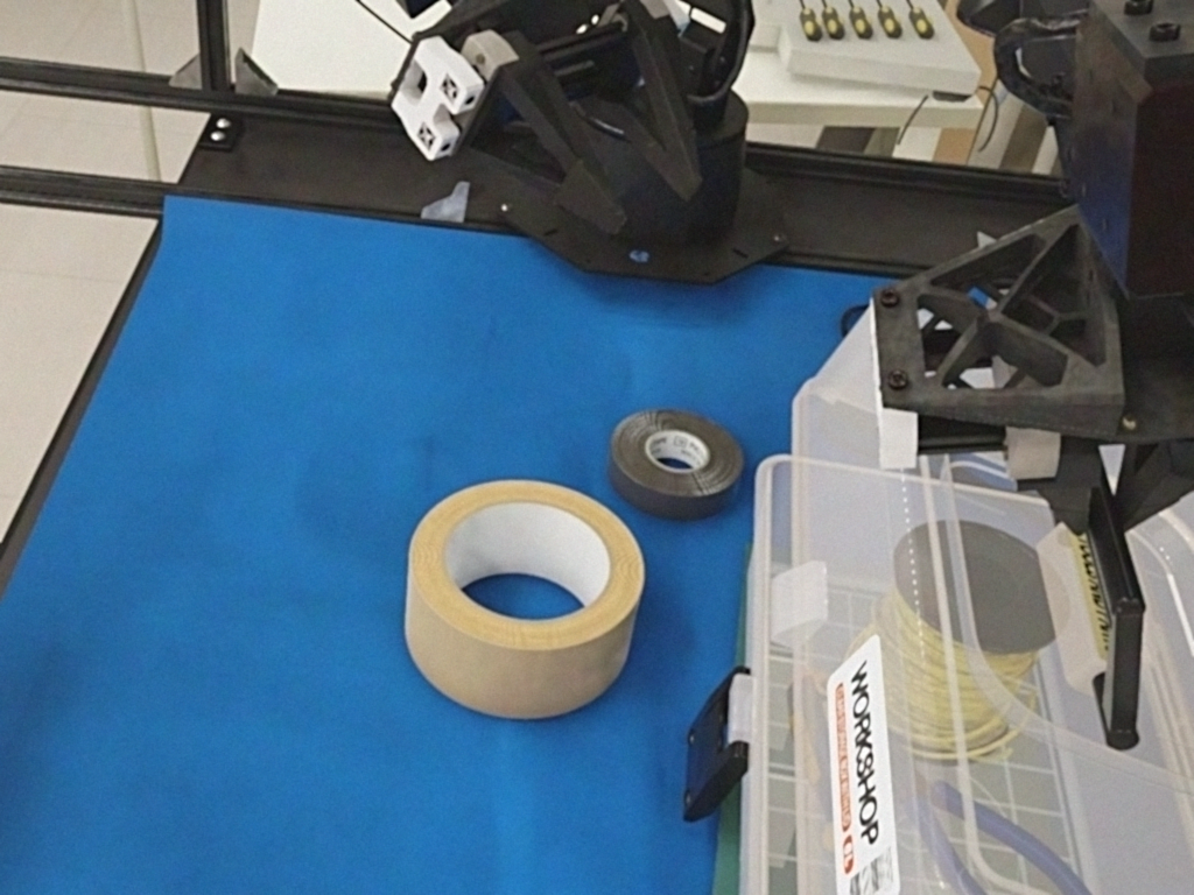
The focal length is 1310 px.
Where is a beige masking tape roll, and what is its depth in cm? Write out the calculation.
Pixel: (458, 552)
Opposite edges: (517, 717), (531, 481)
Span in the image = √((531 - 517)² + (717 - 481)²) = 236 px
True span ≈ 12.0 cm
Depth = focal length · true span / span in the image = 1310 · 12.0 / 236 = 66.6 cm
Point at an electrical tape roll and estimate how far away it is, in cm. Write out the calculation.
Pixel: (664, 487)
Opposite edges: (608, 448), (739, 481)
Span in the image = √((739 - 608)² + (481 - 448)²) = 135 px
True span ≈ 7.5 cm
Depth = focal length · true span / span in the image = 1310 · 7.5 / 135 = 72.8 cm
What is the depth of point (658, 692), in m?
0.631
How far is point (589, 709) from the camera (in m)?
0.618
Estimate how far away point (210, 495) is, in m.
0.692
